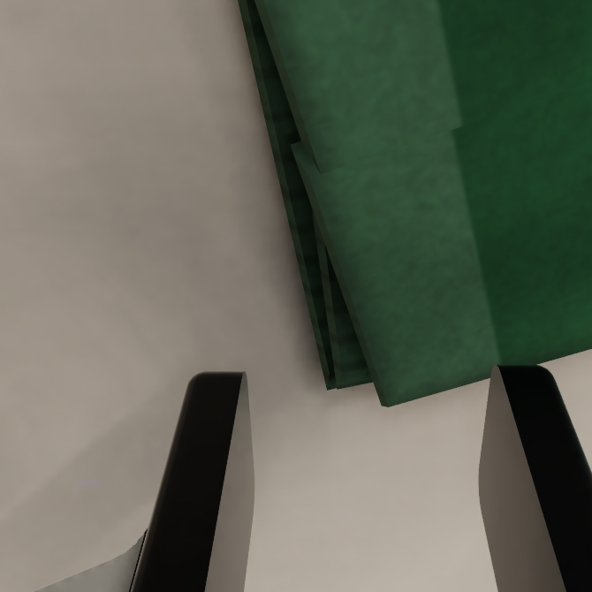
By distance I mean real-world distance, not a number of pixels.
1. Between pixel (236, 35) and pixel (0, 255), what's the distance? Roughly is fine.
2 in
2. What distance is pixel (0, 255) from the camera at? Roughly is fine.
5 in
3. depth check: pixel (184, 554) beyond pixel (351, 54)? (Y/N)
N
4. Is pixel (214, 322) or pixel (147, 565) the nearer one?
Pixel (147, 565)
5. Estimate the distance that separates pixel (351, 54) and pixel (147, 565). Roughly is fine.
3 in
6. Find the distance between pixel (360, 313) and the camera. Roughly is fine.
5 in
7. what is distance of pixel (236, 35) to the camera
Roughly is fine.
4 in
